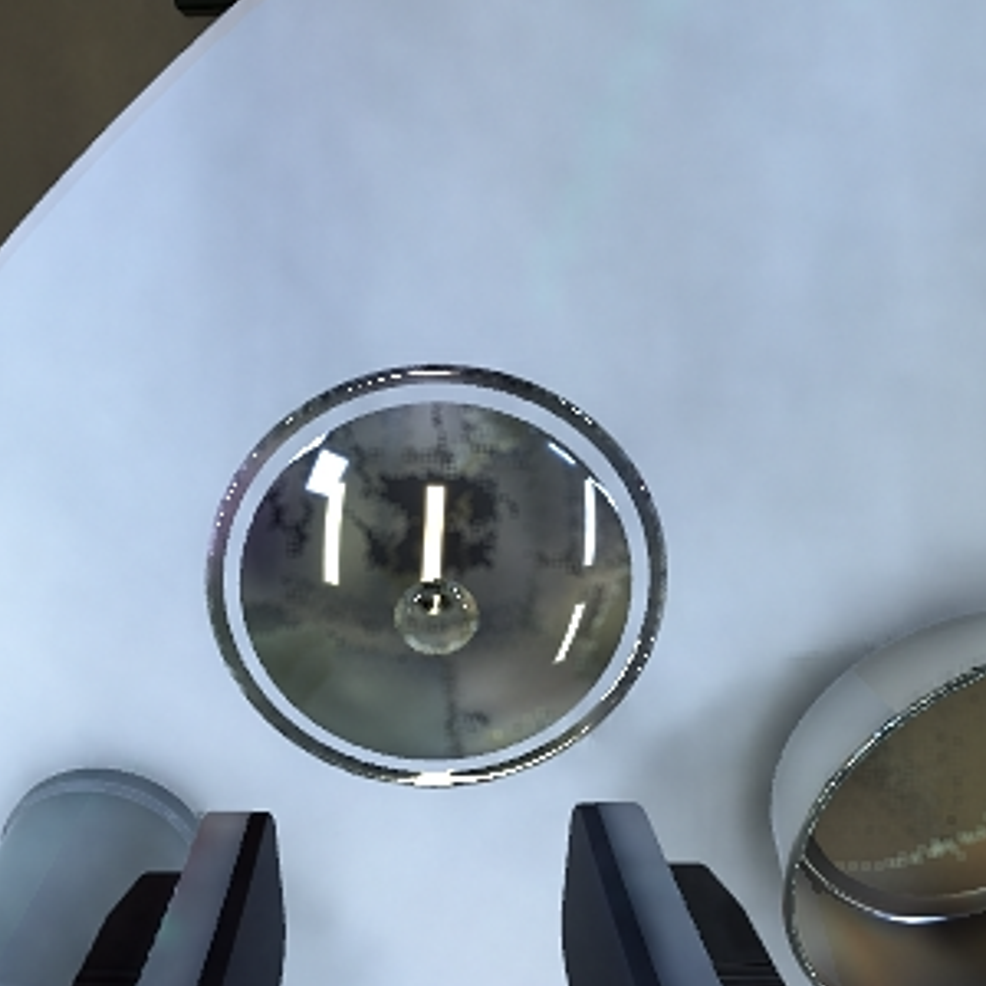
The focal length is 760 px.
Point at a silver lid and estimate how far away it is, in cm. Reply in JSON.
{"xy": [382, 639], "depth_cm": 14.7}
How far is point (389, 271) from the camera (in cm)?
12.9
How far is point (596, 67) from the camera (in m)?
0.118
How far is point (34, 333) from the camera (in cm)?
13.4
